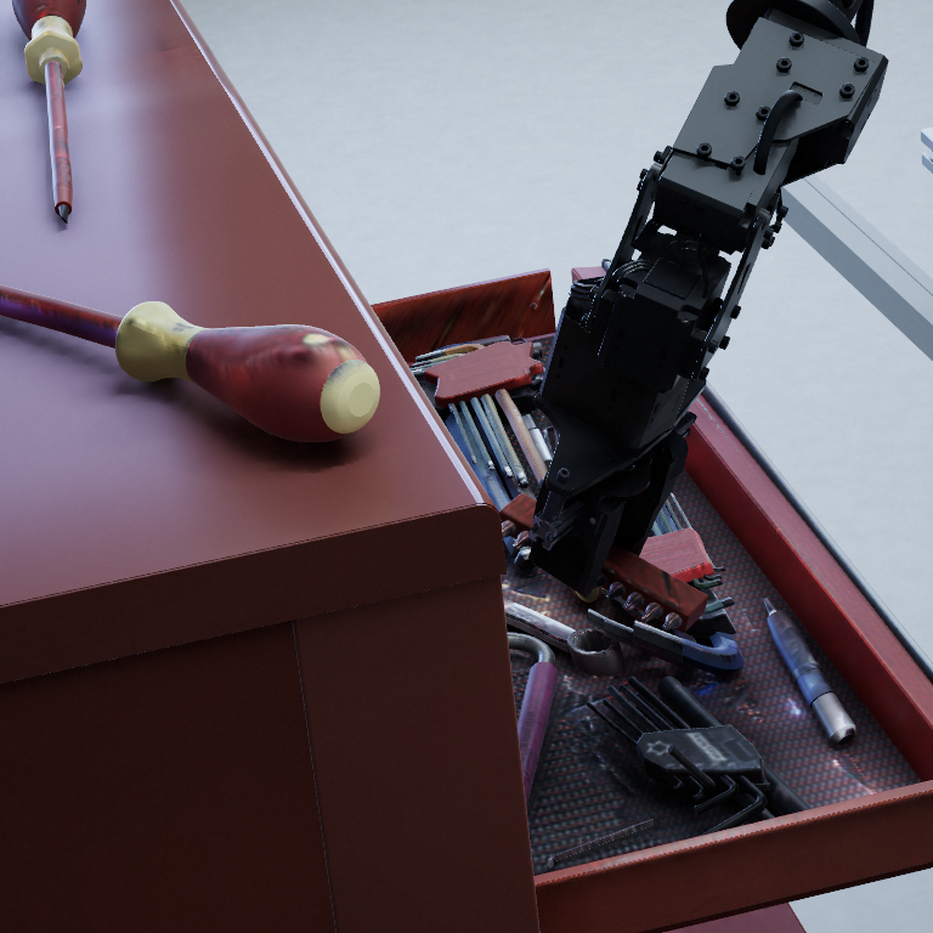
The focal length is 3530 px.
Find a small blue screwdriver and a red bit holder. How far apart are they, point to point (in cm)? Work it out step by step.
Small blue screwdriver: pixel (801, 661), depth ≈ 140.9 cm
Red bit holder: pixel (632, 569), depth ≈ 131.5 cm
Offset across the image ≈ 8.2 cm
Depth offset = 140.9 − 131.5 = 9.4 cm
Total distance = √(offset across the image² + depth offset²) = √(8.2² + 9.4²) = 12.5 cm
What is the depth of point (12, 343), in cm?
128.0
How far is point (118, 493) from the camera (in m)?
1.163
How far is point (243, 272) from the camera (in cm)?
131.6
